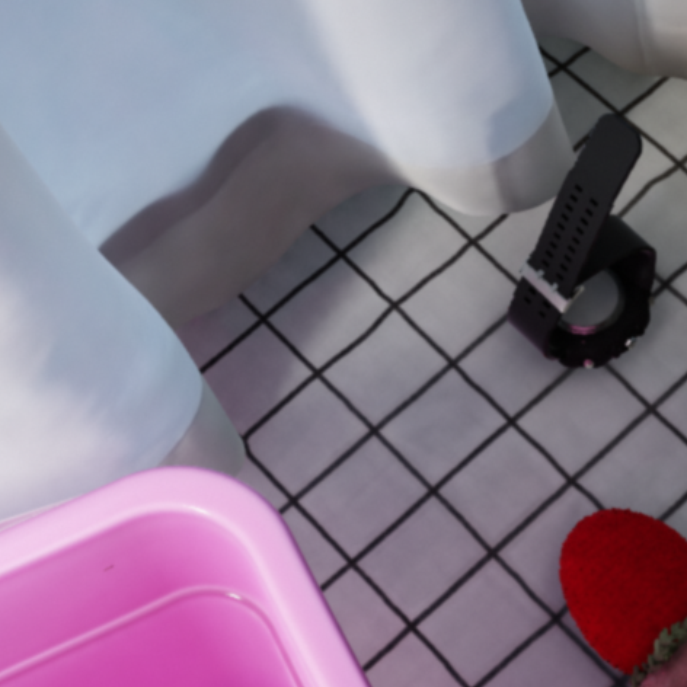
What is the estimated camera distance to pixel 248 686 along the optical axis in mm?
796

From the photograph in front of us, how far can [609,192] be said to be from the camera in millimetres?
775

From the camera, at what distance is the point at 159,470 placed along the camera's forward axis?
664 millimetres

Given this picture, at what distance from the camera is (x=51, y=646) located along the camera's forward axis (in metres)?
0.71

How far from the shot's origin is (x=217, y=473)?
0.66m

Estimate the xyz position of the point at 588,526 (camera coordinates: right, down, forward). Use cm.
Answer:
(10.0, 7.4, 79.7)

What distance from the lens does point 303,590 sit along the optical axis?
0.64 metres

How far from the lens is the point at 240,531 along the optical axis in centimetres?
65.0

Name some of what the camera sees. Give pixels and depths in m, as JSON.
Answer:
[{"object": "black wristwatch", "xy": [561, 306], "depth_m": 0.812}]

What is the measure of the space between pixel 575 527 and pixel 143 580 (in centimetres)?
19.8

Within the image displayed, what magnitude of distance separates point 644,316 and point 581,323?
0.091ft

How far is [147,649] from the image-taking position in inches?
28.91

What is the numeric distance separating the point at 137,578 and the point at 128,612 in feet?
0.07

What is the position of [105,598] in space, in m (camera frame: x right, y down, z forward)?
(-0.084, 0.090, 0.696)

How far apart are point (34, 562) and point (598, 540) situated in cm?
24.3
